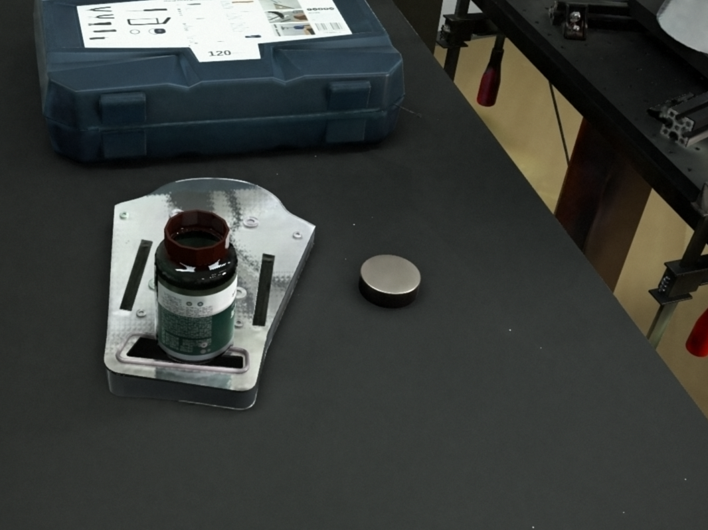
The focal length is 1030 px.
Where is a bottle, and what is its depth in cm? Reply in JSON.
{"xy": [179, 324], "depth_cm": 78.7}
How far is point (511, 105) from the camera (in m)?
2.665
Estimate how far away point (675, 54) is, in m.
1.150
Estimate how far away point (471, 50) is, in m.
2.884
